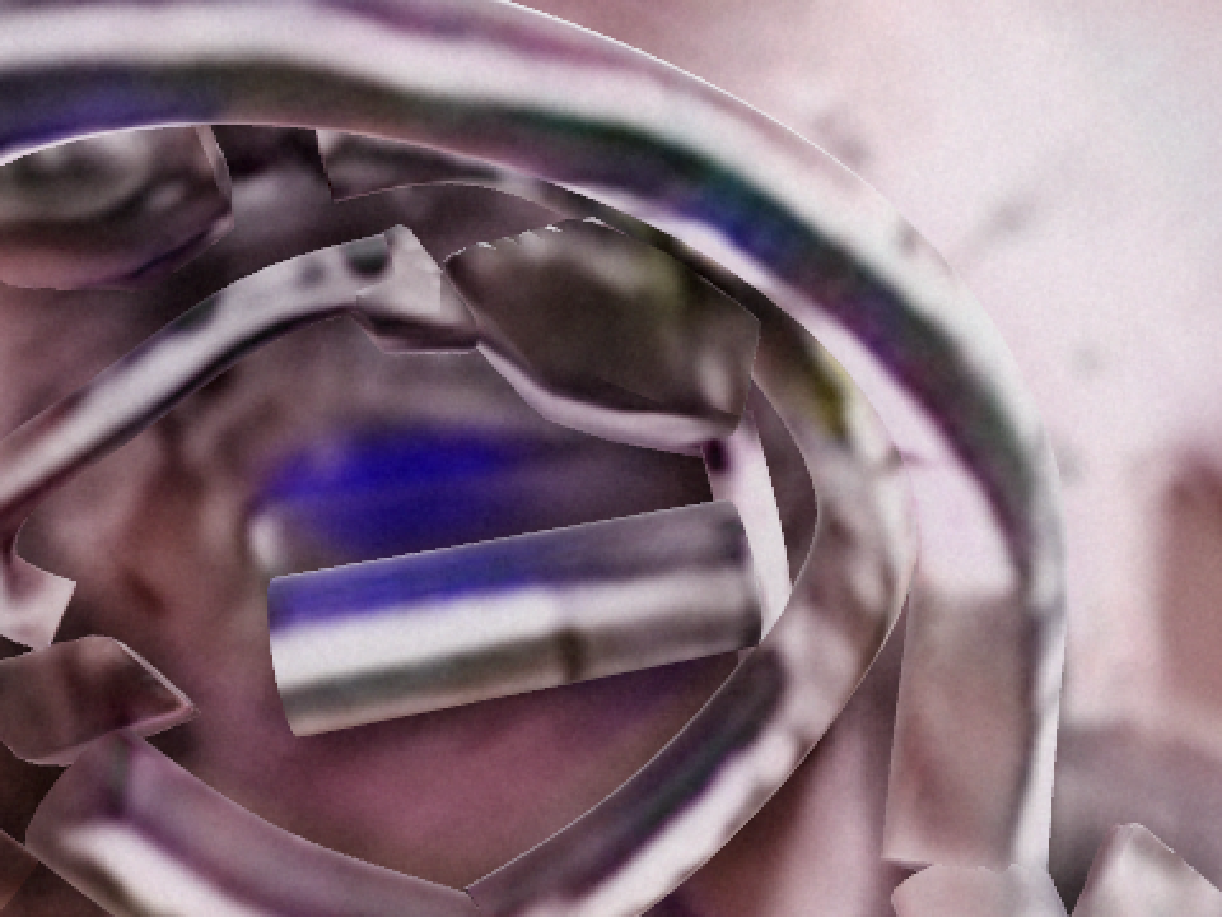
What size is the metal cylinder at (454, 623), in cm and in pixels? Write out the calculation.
Real size ≈ 7.4 cm
Opposite edges: (272, 660), (753, 565)
Size in pixels = √((753 - 272)² + (660 - 565)²) = 490 px
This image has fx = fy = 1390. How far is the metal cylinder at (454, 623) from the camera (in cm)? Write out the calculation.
Distance from the camera = focal length · real size / size in pixels = 1390 · 7.4 / 490 = 21.0 cm
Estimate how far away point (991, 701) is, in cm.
20.8
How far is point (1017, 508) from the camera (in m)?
0.21
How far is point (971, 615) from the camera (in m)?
0.21
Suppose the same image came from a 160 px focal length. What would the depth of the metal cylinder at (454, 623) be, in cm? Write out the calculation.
Distance from the camera = focal length · real size / size in pixels = 160 · 7.4 / 490 = 2.4 cm
